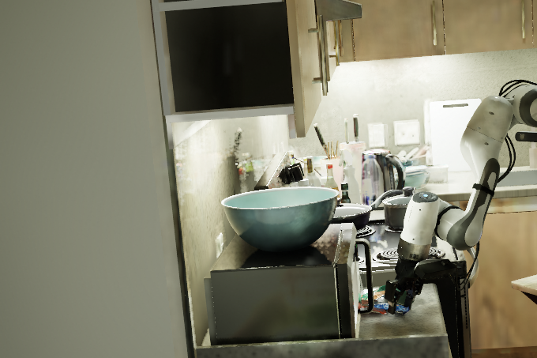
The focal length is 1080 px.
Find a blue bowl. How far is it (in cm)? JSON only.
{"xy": [287, 230], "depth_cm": 259.3}
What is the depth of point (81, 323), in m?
2.390
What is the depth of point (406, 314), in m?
3.051
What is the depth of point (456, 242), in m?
2.926
